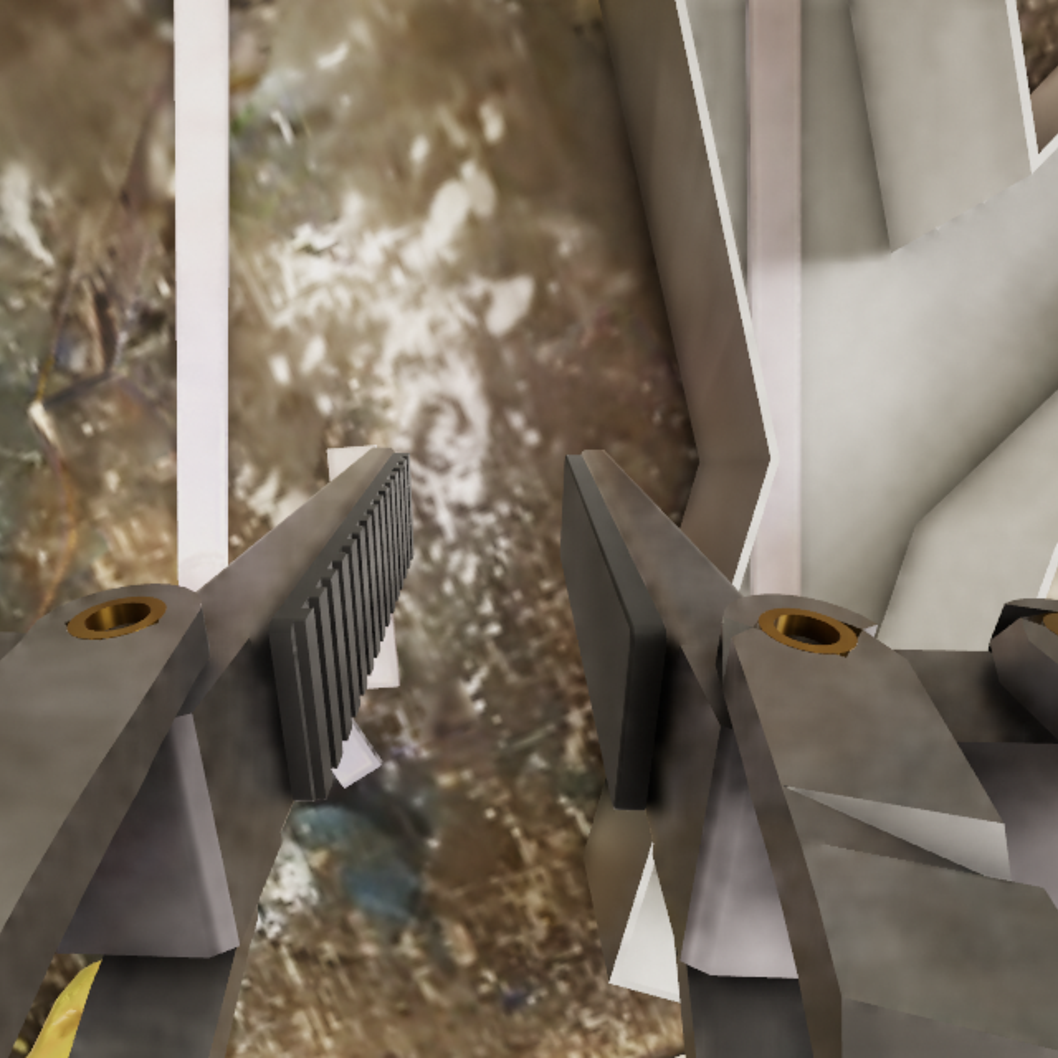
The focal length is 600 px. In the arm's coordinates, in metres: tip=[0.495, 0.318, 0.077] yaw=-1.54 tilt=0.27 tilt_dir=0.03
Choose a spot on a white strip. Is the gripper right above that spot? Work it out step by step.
White strip: pixel (209, 35)
Going straight down, the gripper lands at: (494, 491)
Offset right in the image ~ -0.088 m
Offset up in the image ~ 0.136 m
Image right, in the arm's axes = (cos(yaw), sin(yaw)) = (cos(-1.54), sin(-1.54)) = (0.031, -1.000)
Image up, in the arm's axes = (-sin(yaw), cos(yaw)) = (1.000, 0.031)
Move = offset right * image right + offset up * image up = -0.088 * (0.031, -1.000) + 0.136 * (1.000, 0.031) = (0.133, 0.092) m
New position = tip + move = (0.495, 0.318) + (0.133, 0.092) = (0.628, 0.410) m
Length of the move = sqrt(0.133**2 + 0.092**2) = 0.162 m
Lined up (within 0.02 m)? 0.162 >= 0.02, so no
